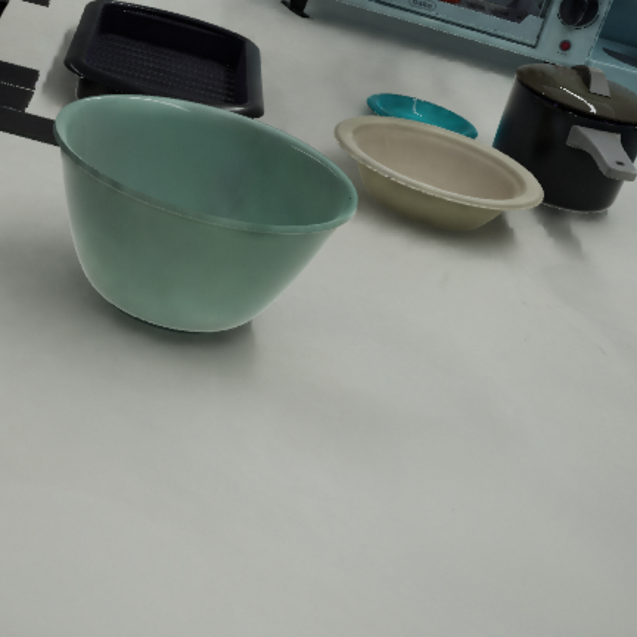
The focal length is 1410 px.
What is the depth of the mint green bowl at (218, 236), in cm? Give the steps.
Physical span ≈ 13.5 cm
Opposite edges: (63, 186), (319, 250)
Apparent span = √((319 - 63)² + (250 - 186)²) = 264 px
Distance = focal length · physical span / apparent span = 1410 · 13.5 / 264 = 72.1 cm
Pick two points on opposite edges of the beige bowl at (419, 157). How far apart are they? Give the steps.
Physical span ≈ 14.0 cm
Opposite edges: (337, 144), (529, 208)
Apparent span = √((529 - 337)² + (208 - 144)²) = 202 px
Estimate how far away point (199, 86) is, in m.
1.153
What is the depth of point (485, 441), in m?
0.735
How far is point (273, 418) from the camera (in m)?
0.700
